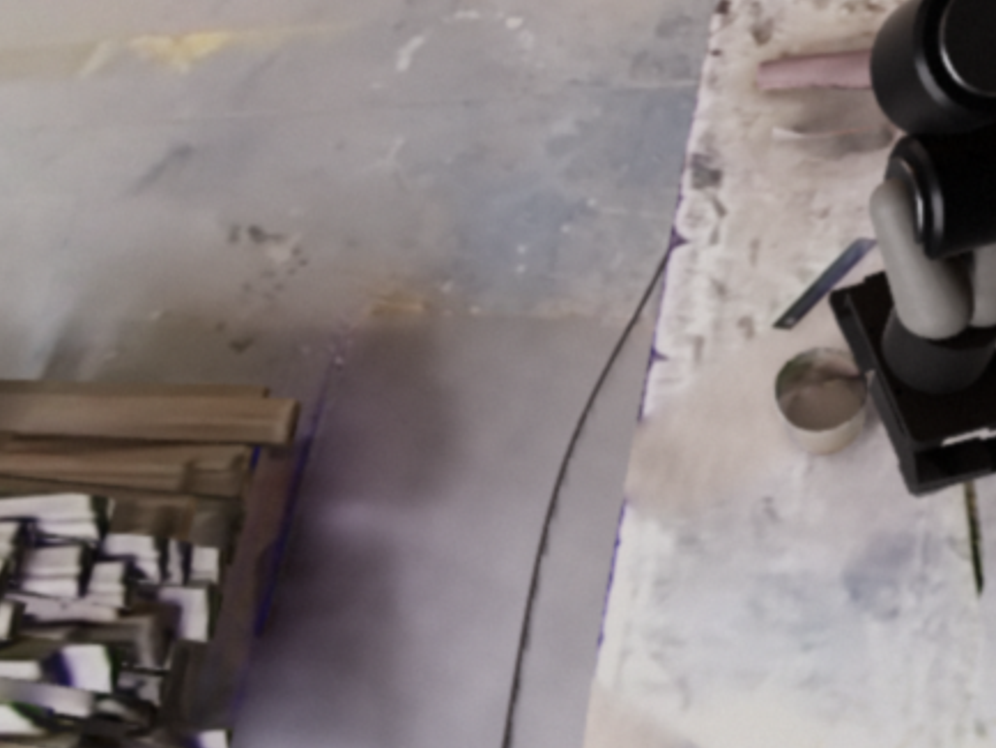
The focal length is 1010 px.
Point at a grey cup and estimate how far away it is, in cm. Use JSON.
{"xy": [810, 385], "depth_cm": 74.9}
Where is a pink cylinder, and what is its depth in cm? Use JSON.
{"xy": [838, 70], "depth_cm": 80.8}
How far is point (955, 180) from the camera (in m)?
0.440
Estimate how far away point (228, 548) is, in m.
1.503
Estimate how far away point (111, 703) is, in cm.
136.6
